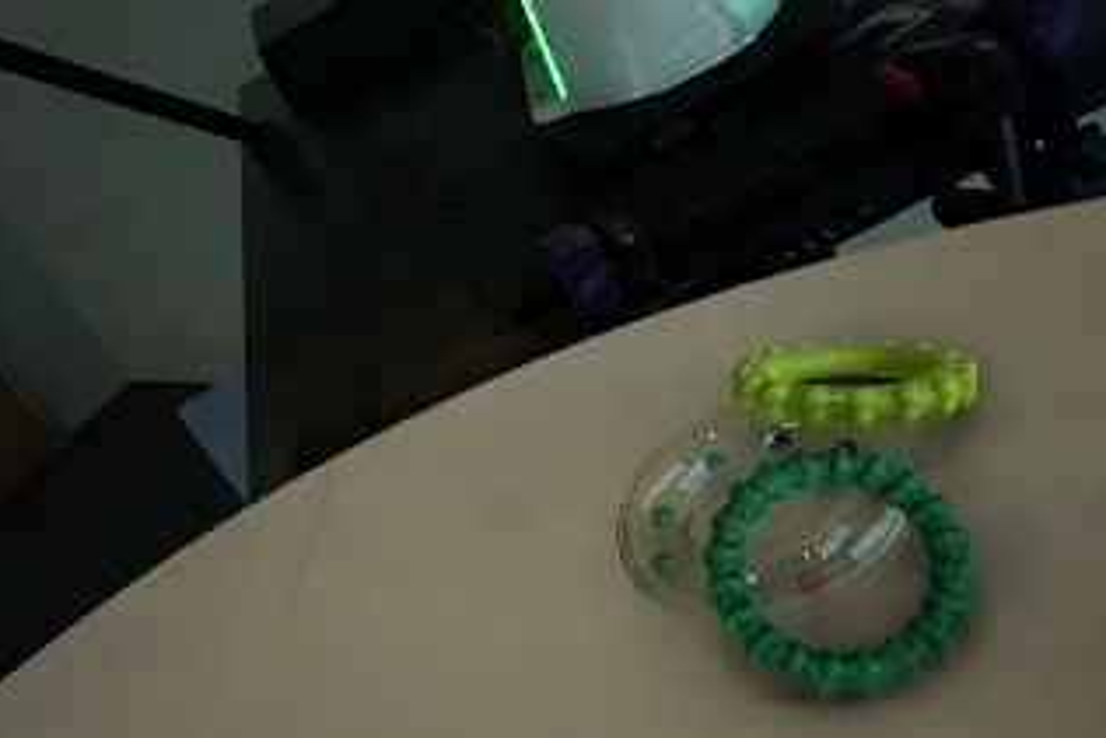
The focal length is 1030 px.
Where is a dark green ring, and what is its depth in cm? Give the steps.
Position in the image: (932, 631)
Opposite edges: (707, 581), (968, 558)
Apparent size = sqrt((968 - 707)**2 + (581 - 558)**2) = 262 px
Physical size ~ 6.1 cm
Distance from the camera = focal length * physical size / apparent size = 1030 * 6.1 / 262 = 24.0 cm
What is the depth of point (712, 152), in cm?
59.3
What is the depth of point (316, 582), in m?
0.390
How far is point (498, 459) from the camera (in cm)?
39.4
